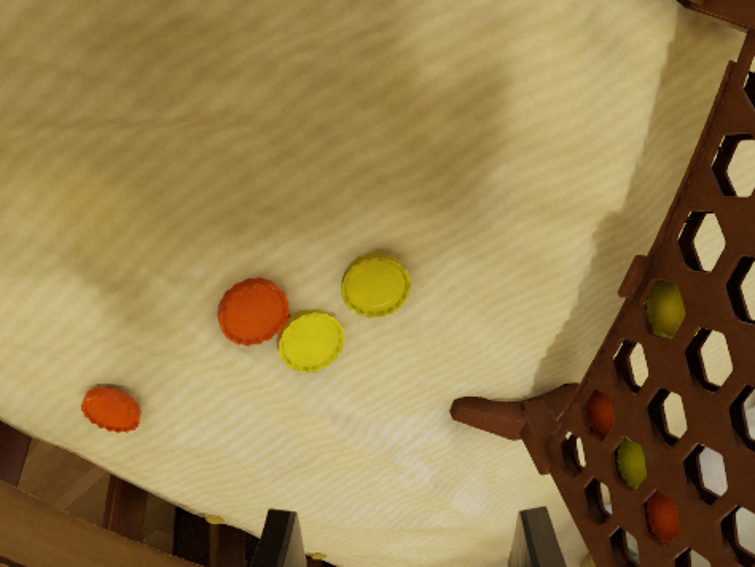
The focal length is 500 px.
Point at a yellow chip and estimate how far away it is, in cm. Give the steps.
Location: (387, 279)
Edge pixels: (341, 289), (410, 280)
Size in the image = √((410 − 341)² + (289 − 280)²) = 70 px
Actual size ≈ 3.2 cm
Depth = focal length × actual size / size in the image = 500 × 3.2 / 70 = 22.9 cm
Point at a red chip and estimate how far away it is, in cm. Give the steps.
Location: (262, 320)
Edge pixels: (219, 324), (286, 298)
Size in the image = √((286 − 219)² + (324 − 298)²) = 72 px
Actual size ≈ 3.1 cm
Depth = focal length × actual size / size in the image = 500 × 3.1 / 72 = 21.5 cm
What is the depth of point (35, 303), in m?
0.17
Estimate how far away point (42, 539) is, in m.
0.22
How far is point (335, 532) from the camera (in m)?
0.35
